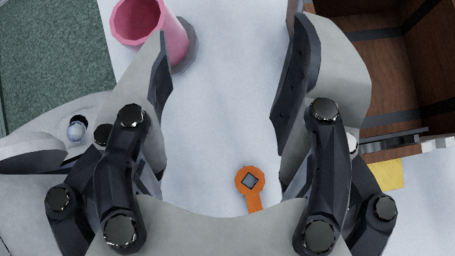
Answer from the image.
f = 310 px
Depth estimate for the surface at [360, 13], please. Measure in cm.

25.1

